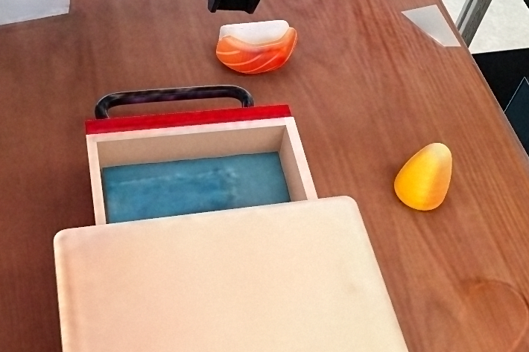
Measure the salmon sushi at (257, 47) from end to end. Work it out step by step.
Real size ≈ 5.7 cm
Edge pixels: (216, 51), (295, 44)
Apparent size = √((295 - 216)² + (51 - 44)²) = 79 px
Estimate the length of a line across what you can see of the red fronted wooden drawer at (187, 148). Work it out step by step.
Real size ≈ 11.1 cm
Edge pixels: (88, 161), (299, 135)
Apparent size = √((299 - 88)² + (161 - 135)²) = 213 px
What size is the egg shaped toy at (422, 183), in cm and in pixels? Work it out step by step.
Real size ≈ 4.5 cm
Edge pixels: (403, 203), (451, 155)
Apparent size = √((451 - 403)² + (203 - 155)²) = 68 px
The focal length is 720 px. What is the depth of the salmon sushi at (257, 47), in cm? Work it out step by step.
Depth = focal length × real size / apparent size = 720 × 5.7 / 79 = 51.9 cm
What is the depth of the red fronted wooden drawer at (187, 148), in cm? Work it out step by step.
Depth = focal length × real size / apparent size = 720 × 11.1 / 213 = 37.5 cm
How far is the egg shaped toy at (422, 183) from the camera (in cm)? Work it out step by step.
Depth = focal length × real size / apparent size = 720 × 4.5 / 68 = 47.6 cm
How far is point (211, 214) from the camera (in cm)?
33.7
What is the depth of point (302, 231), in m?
0.338
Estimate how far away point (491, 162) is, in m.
0.504
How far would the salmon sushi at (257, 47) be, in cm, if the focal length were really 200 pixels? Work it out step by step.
Depth = focal length × real size / apparent size = 200 × 5.7 / 79 = 14.4 cm
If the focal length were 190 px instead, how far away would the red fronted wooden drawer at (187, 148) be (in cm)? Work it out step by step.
Depth = focal length × real size / apparent size = 190 × 11.1 / 213 = 9.9 cm
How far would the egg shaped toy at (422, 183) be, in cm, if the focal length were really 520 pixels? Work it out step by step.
Depth = focal length × real size / apparent size = 520 × 4.5 / 68 = 34.4 cm
